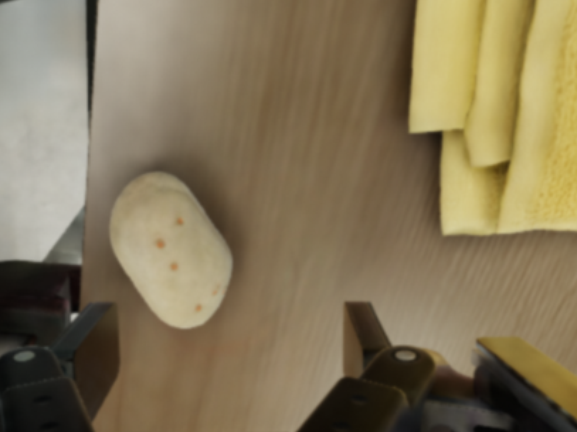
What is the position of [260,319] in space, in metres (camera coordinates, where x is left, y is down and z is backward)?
(0.012, 0.045, -0.259)

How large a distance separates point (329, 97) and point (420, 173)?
4.7cm

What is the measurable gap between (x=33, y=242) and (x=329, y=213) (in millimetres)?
924

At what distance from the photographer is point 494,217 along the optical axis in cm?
23.3

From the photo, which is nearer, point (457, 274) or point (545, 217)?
point (545, 217)

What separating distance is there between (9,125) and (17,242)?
21.6 cm

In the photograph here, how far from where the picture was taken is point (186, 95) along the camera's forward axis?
0.216m

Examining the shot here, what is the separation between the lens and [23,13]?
0.868 meters

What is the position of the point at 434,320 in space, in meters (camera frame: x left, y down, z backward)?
(-0.064, 0.046, -0.261)

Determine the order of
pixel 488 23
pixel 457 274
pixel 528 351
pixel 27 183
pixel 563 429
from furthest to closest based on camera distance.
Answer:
pixel 27 183, pixel 457 274, pixel 488 23, pixel 528 351, pixel 563 429

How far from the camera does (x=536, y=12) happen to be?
0.184m

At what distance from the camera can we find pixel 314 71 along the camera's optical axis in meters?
0.214

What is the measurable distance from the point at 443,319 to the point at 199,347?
0.108 m

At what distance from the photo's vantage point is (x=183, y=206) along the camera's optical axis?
209mm

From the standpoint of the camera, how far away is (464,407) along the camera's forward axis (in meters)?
0.114

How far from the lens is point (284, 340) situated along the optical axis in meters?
0.264

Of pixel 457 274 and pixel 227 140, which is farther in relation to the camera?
pixel 457 274

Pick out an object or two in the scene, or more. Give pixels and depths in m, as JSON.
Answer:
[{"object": "beige potato", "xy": [149, 213], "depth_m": 0.205}]
